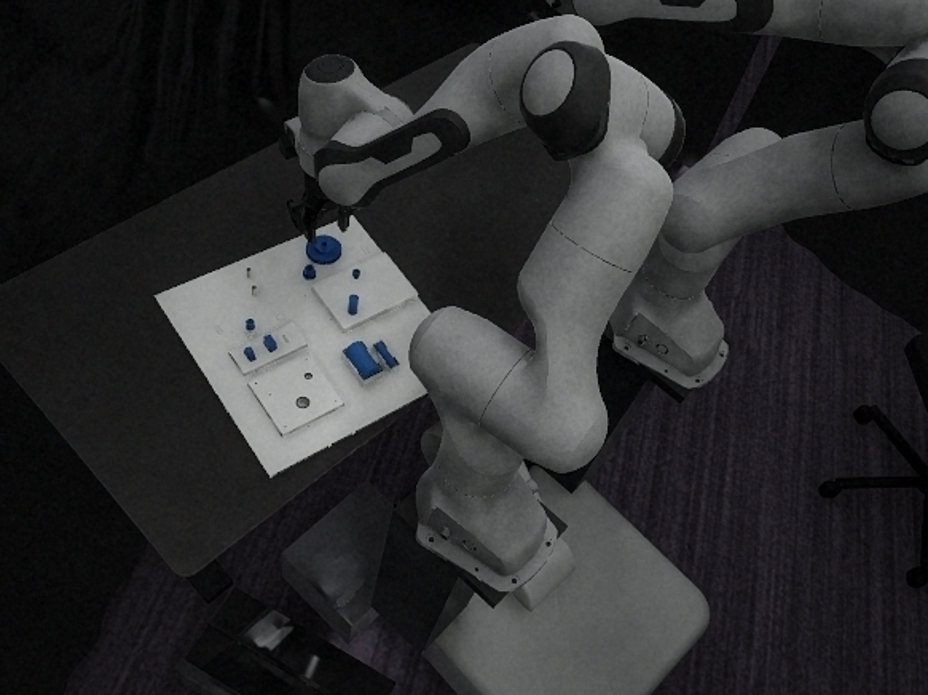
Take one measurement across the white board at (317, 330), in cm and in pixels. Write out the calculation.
Real size ≈ 38.1 cm
Edge pixels: (212, 387), (409, 282)
Size in the image = sqrt((409 - 212)^2 + (387 - 282)^2) = 223 px
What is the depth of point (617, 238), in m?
0.866
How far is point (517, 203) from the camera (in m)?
1.636
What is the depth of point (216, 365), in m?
1.341
